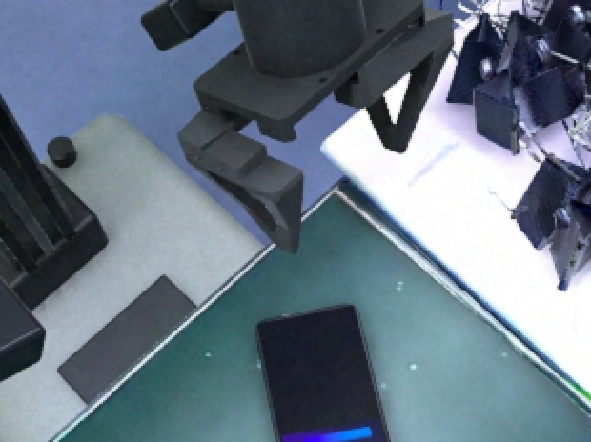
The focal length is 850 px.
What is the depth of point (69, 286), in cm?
120.3
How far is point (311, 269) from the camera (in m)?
0.574
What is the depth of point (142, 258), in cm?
120.3
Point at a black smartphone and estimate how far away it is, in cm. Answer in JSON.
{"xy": [334, 359], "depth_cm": 54.2}
